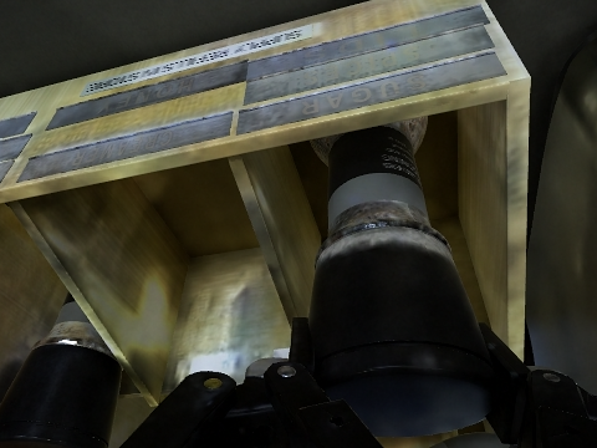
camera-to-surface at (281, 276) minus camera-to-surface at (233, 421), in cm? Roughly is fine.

9

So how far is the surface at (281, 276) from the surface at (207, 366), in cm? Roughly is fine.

11

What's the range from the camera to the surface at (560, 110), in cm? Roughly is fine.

22

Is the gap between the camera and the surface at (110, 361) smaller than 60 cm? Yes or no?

Yes.

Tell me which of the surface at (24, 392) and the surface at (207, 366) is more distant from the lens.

surface at (207, 366)

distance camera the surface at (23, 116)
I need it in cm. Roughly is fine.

22

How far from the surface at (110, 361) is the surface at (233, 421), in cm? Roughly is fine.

17

